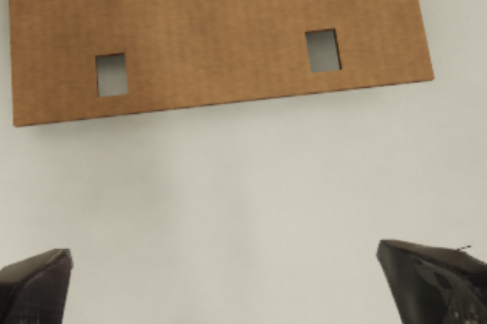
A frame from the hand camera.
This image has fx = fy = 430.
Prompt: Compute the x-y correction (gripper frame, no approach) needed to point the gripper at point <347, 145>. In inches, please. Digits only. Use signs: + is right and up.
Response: (+2.9, -0.9)

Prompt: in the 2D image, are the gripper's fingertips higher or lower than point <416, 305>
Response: higher

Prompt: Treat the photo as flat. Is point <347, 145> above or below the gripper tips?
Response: above

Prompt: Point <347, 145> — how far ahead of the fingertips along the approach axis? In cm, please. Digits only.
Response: 12.9

